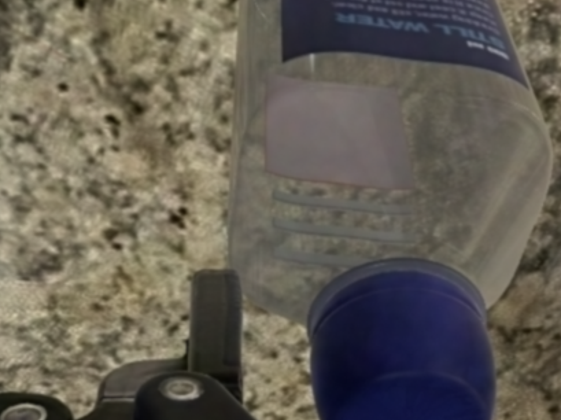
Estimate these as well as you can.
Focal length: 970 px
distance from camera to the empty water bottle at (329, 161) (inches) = 7
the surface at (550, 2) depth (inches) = 12
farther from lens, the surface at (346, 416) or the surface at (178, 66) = surface at (178, 66)
